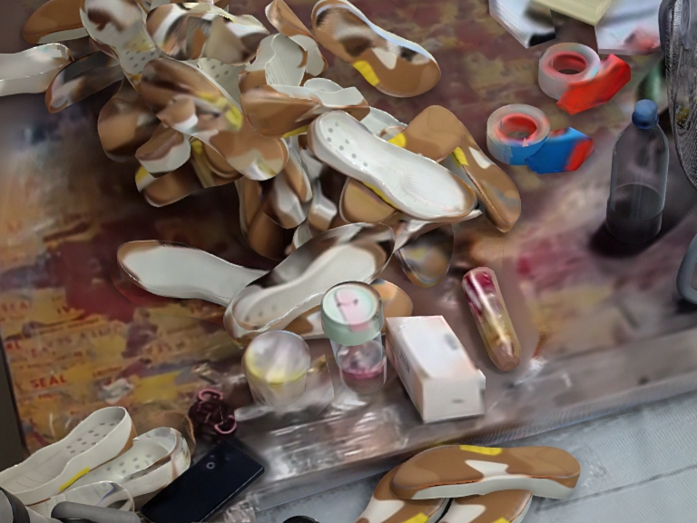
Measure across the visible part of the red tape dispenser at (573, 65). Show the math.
Actual size ≈ 13.5 cm
Edges: (553, 45), (608, 101)
Apparent size = √((608 − 553)² + (101 − 45)²) = 78 px
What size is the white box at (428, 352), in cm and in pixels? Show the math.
Actual size ≈ 16.3 cm
Edges: (408, 316), (463, 415)
Apparent size = √((463 − 408)² + (415 − 316)²) = 113 px
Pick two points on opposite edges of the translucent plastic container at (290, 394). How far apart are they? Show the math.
Actual size ≈ 14.7 cm
Edges: (234, 412), (331, 381)
Apparent size = √((331 − 234)² + (412 − 381)²) = 102 px
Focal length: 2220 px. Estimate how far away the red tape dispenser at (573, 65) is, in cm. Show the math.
Depth = focal length × actual size / apparent size = 2220 × 13.5 / 78 = 384.2 cm
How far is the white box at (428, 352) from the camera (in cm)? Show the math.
Depth = focal length × actual size / apparent size = 2220 × 16.3 / 113 = 320.2 cm
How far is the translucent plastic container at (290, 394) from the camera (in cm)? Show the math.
Depth = focal length × actual size / apparent size = 2220 × 14.7 / 102 = 319.9 cm
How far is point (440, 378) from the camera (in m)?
3.105
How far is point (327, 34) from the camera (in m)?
3.483
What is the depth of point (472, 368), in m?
3.119
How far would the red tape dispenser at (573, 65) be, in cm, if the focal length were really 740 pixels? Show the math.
Depth = focal length × actual size / apparent size = 740 × 13.5 / 78 = 128.1 cm
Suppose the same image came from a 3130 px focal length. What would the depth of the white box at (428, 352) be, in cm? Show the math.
Depth = focal length × actual size / apparent size = 3130 × 16.3 / 113 = 451.5 cm
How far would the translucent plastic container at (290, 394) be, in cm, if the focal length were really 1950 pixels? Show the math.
Depth = focal length × actual size / apparent size = 1950 × 14.7 / 102 = 281.0 cm
